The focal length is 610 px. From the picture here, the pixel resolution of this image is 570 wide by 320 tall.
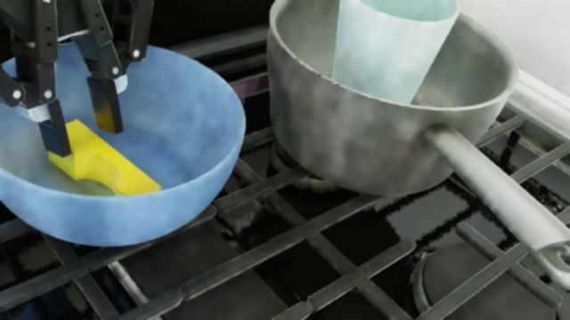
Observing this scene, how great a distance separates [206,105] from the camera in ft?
1.478

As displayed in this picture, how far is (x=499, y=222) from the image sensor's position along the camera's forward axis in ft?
1.870

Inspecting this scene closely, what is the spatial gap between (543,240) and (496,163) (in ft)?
1.053

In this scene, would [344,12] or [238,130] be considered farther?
[344,12]

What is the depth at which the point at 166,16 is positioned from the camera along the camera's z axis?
1.970ft

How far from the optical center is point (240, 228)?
1.667 ft

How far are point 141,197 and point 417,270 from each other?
244mm

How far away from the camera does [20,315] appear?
0.411 meters

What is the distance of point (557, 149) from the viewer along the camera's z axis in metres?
0.562

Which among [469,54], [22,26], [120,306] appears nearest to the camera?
[22,26]

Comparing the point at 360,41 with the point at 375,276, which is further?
the point at 375,276

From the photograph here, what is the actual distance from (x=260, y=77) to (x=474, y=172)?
364 mm

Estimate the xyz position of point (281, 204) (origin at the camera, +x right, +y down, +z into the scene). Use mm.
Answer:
(-2, 33, 446)

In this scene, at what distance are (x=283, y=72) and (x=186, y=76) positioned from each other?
0.247ft

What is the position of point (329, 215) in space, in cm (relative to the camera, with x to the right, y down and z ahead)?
(3.3, 4.0, 44.5)

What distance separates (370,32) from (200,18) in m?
0.254

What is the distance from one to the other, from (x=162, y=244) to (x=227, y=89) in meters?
0.121

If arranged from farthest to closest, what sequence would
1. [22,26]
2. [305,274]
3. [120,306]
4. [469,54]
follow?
[469,54] > [305,274] > [120,306] > [22,26]

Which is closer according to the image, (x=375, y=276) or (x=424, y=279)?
(x=424, y=279)

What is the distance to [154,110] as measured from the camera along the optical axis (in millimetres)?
469

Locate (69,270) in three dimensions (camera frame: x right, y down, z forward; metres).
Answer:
(-0.130, 0.067, 0.370)

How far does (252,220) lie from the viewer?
0.518 m

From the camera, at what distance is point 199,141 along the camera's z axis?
0.454 metres
